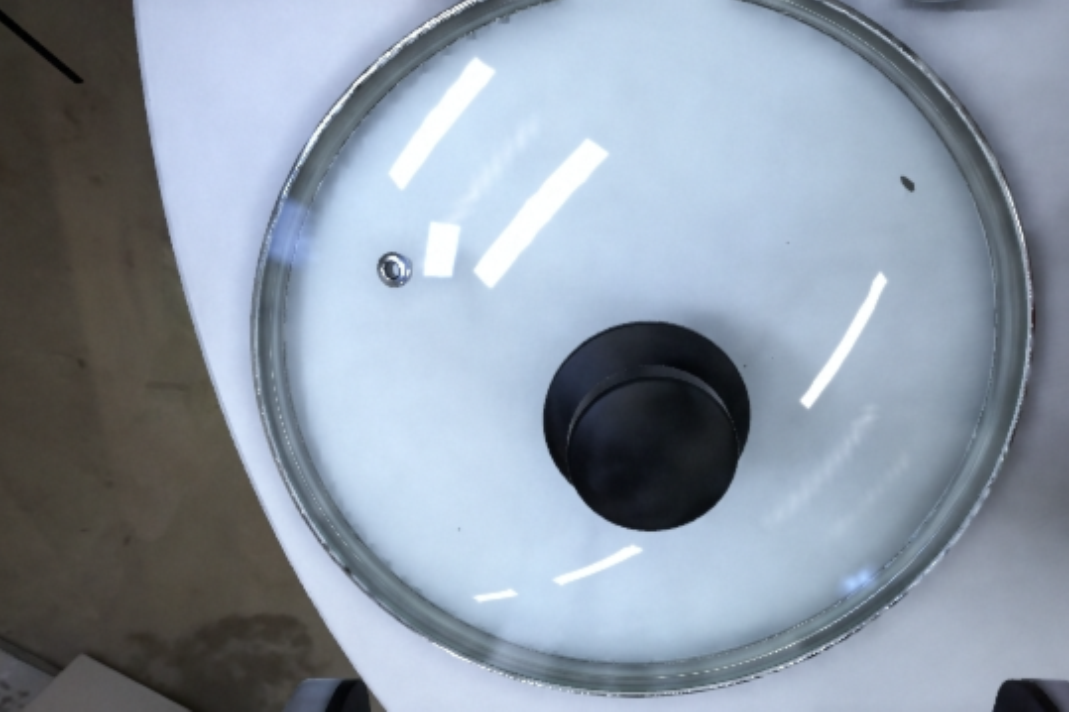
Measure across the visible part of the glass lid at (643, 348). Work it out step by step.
Physical size ~ 24.4 cm
Edges: (249, 348), (1033, 348)
Apparent size = 1033 - 249 = 784 px
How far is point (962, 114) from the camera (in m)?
0.17
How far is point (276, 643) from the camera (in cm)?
115.4
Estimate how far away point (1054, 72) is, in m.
0.18
